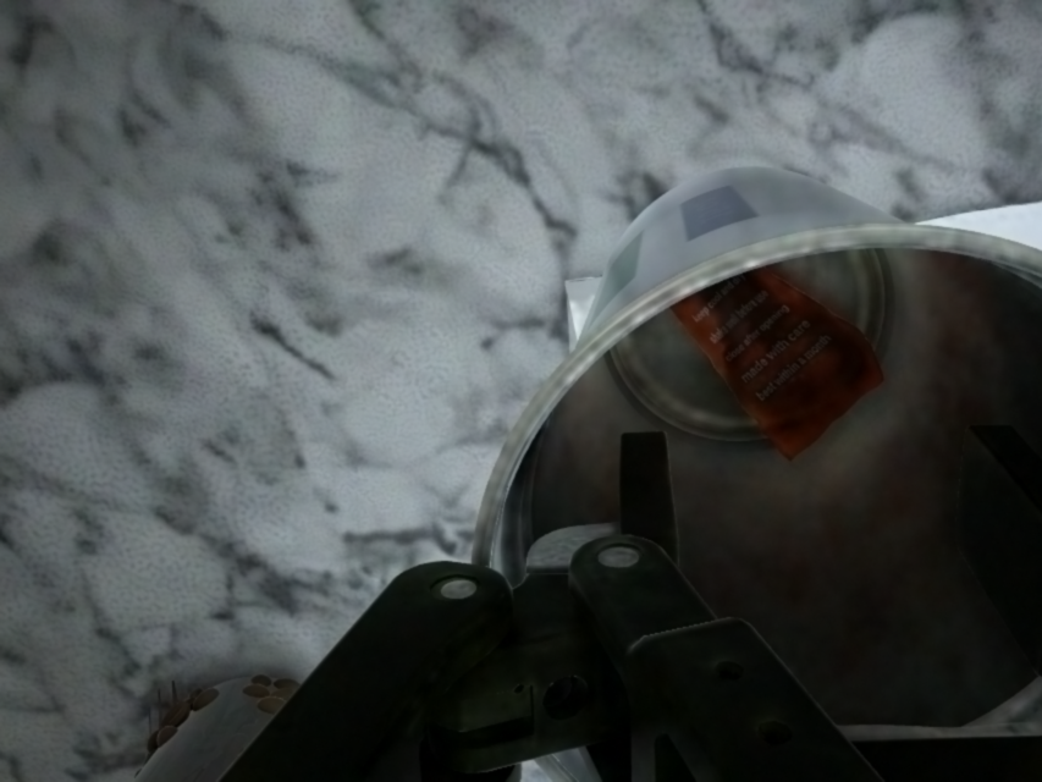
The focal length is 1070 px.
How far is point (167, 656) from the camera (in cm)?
39.4
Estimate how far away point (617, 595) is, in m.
0.114
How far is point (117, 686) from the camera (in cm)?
39.7
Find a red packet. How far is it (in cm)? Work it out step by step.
Position in the image: (761, 319)
Opposite edges: (728, 384), (829, 309)
Size in the image = √((829 - 728)² + (384 - 309)²) = 126 px
True size ≈ 2.8 cm
Distance from the camera = focal length · true size / size in the image = 1070 · 2.8 / 126 = 23.8 cm
